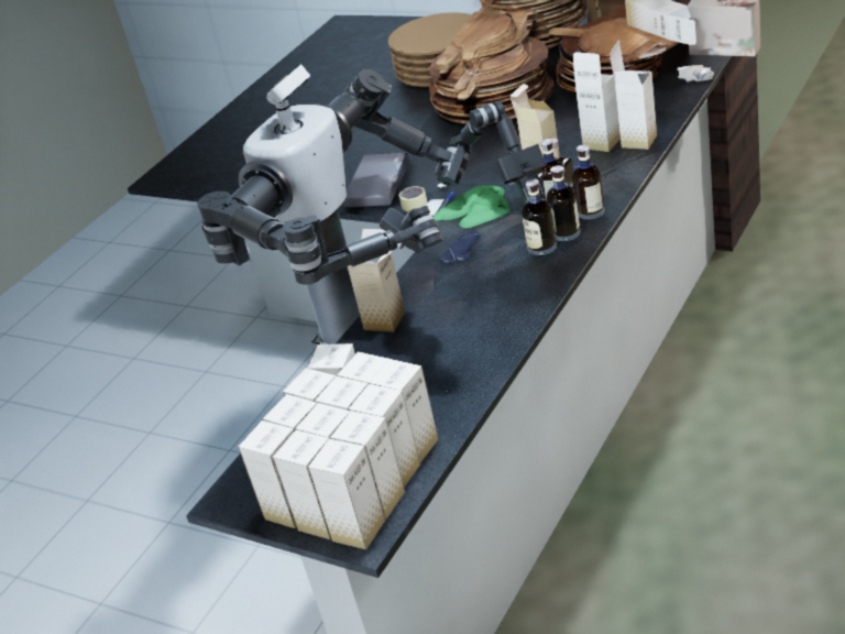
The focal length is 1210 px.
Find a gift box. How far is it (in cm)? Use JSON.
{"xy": [635, 108], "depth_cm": 418.8}
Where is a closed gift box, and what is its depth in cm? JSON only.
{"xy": [423, 432], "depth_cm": 312.9}
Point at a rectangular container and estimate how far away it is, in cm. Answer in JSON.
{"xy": [386, 175], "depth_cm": 437.5}
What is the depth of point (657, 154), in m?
4.220
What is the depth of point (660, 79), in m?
4.687
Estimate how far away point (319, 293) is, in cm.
381.7
